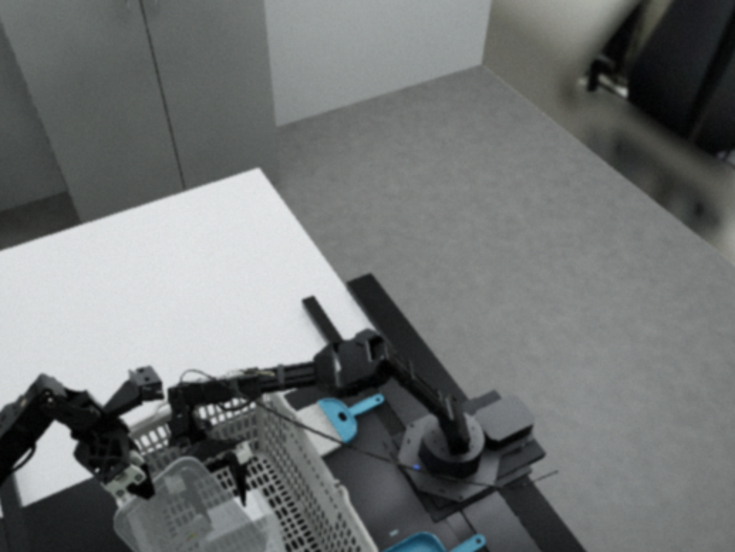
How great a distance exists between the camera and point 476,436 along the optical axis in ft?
4.497

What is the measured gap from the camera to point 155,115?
2658 millimetres

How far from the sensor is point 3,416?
2.777 ft

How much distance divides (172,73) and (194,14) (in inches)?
8.92

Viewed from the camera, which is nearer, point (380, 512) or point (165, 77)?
point (380, 512)

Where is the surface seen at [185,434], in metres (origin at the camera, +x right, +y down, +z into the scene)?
(-0.310, 0.271, 1.131)

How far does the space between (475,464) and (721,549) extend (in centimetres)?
120.0

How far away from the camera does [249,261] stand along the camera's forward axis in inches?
73.87

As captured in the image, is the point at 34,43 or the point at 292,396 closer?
the point at 292,396

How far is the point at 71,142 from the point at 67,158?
68mm

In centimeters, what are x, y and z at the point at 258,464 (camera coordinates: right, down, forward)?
(-23.3, 40.2, 141.5)

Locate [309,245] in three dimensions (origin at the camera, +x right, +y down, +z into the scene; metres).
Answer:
(-0.165, -0.083, 1.924)

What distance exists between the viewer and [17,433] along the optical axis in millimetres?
828

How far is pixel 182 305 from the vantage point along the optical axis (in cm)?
175.9

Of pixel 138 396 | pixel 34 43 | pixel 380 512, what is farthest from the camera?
pixel 34 43

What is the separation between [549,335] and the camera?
2.635 m

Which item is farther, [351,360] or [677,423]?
[677,423]

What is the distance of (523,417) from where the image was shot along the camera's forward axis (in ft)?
4.715

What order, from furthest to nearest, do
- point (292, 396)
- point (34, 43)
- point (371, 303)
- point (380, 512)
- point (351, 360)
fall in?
point (34, 43) > point (371, 303) > point (292, 396) > point (380, 512) > point (351, 360)

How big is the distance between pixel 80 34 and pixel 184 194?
0.747 m

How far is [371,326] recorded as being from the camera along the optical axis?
5.653 feet

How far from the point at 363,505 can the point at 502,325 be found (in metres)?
1.438

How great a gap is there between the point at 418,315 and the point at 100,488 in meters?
1.551
